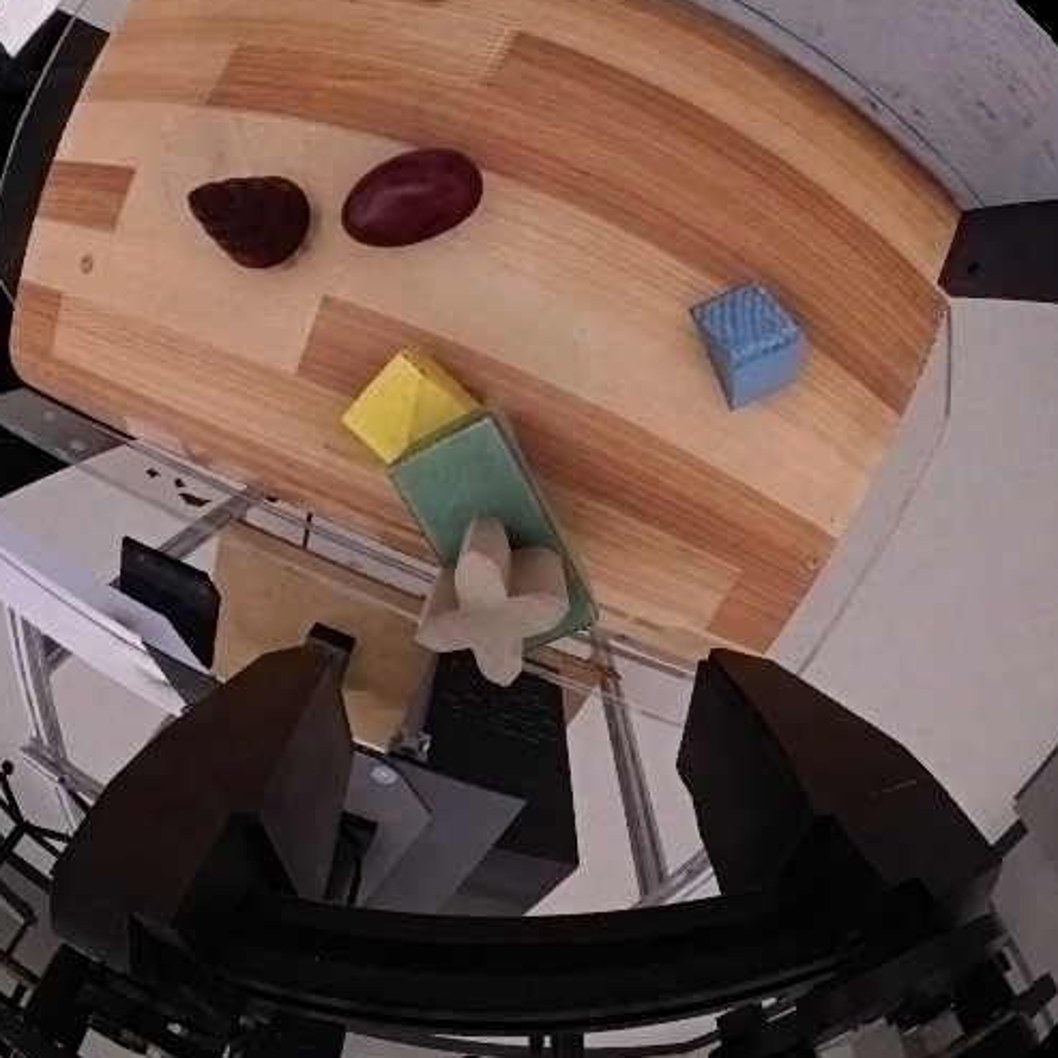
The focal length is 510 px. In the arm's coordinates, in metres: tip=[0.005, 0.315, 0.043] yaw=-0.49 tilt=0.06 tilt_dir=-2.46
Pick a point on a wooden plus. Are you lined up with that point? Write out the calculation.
Wooden plus: pixel (509, 591)
Going straight down, the gripper lands at: (518, 614)
Gap right in the picture ~ -0.002 m
Gap up in the picture ~ 0.004 m
Picture right, in the arm's axes = (cos(yaw), sin(yaw)) = (cos(-0.49), sin(-0.49)) = (0.882, -0.471)
Picture up, in the arm's axes = (-sin(yaw), cos(yaw)) = (0.471, 0.882)
Move = gap right * picture right + gap up * picture up = -0.002 * (0.882, -0.471) + 0.004 * (0.471, 0.882) = (0.000, 0.004) m
Target = tip + move = (0.005, 0.315) + (0.000, 0.004) = (0.005, 0.319) m
Distance to move = sqrt(0.000**2 + 0.004**2) = 0.004 m
Lined up (within 0.02 m)? 0.004 < 0.02, so yes
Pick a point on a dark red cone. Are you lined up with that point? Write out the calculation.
Dark red cone: pixel (271, 228)
Going straight down, the gripper lands at: (518, 614)
Gap right in the picture ~ -0.076 m
Gap up in the picture ~ 0.093 m
Picture right, in the arm's axes = (cos(yaw), sin(yaw)) = (cos(-0.49), sin(-0.49)) = (0.882, -0.471)
Picture up, in the arm's axes = (-sin(yaw), cos(yaw)) = (0.471, 0.882)
Move = gap right * picture right + gap up * picture up = -0.076 * (0.882, -0.471) + 0.093 * (0.471, 0.882) = (-0.023, 0.118) m
Target = tip + move = (0.005, 0.315) + (-0.023, 0.118) = (-0.018, 0.433) m
Distance to move = sqrt((-0.023)**2 + 0.118**2) = 0.120 m
Lined up (within 0.02 m)? 0.120 >= 0.02, so no
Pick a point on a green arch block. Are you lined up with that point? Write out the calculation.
Green arch block: pixel (430, 473)
Going straight down, the gripper lands at: (518, 614)
Gap right in the picture ~ -0.020 m
Gap up in the picture ~ 0.023 m
Picture right, in the arm's axes = (cos(yaw), sin(yaw)) = (cos(-0.49), sin(-0.49)) = (0.882, -0.471)
Picture up, in the arm's axes = (-sin(yaw), cos(yaw)) = (0.471, 0.882)
Move = gap right * picture right + gap up * picture up = -0.020 * (0.882, -0.471) + 0.023 * (0.471, 0.882) = (-0.007, 0.030) m
Target = tip + move = (0.005, 0.315) + (-0.007, 0.030) = (-0.002, 0.345) m
Distance to move = sqrt((-0.007)**2 + 0.030**2) = 0.031 m
Lined up (within 0.02 m)? 0.031 >= 0.02, so no
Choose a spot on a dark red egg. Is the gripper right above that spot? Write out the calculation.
Dark red egg: pixel (434, 200)
Going straight down, the gripper lands at: (518, 614)
Gap right in the picture ~ -0.025 m
Gap up in the picture ~ 0.099 m
Picture right, in the arm's axes = (cos(yaw), sin(yaw)) = (cos(-0.49), sin(-0.49)) = (0.882, -0.471)
Picture up, in the arm's axes = (-sin(yaw), cos(yaw)) = (0.471, 0.882)
Move = gap right * picture right + gap up * picture up = -0.025 * (0.882, -0.471) + 0.099 * (0.471, 0.882) = (0.025, 0.099) m
Target = tip + move = (0.005, 0.315) + (0.025, 0.099) = (0.030, 0.414) m
Distance to move = sqrt(0.025**2 + 0.099**2) = 0.102 m
Lined up (within 0.02 m)? 0.102 >= 0.02, so no
